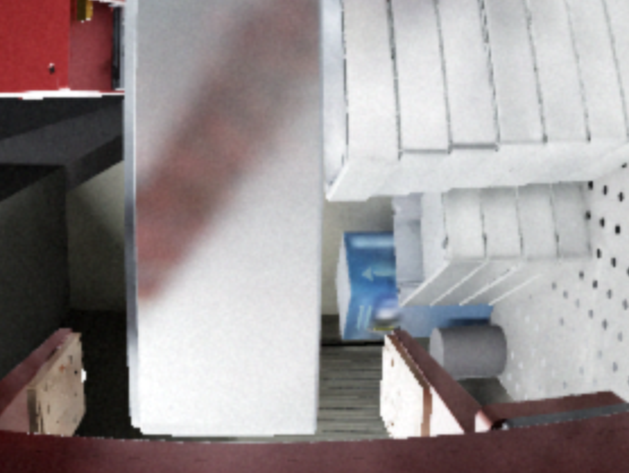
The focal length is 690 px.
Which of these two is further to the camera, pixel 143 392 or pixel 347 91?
pixel 347 91

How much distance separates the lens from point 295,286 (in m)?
0.150

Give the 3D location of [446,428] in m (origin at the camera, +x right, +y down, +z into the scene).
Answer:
(0.025, 0.036, 0.123)

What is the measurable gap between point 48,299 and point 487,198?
2.461 ft

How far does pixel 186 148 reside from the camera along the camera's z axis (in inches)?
5.60

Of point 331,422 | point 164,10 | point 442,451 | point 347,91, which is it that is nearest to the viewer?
point 442,451

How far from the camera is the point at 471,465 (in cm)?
8.2

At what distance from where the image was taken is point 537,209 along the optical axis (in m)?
0.743

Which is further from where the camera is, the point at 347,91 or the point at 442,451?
the point at 347,91

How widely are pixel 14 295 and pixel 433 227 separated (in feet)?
1.969

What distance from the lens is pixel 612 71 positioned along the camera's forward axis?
58.0 cm

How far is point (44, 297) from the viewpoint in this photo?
1.079 meters

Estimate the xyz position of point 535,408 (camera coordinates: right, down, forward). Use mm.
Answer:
(35, 28, 104)

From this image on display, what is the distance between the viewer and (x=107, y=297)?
1.261 m

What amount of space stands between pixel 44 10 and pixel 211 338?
19.8cm

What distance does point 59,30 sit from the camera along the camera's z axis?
0.271m

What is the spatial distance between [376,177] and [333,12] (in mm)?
239

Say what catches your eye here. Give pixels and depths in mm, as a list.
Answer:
- silver metal box (200, 259): 146 mm
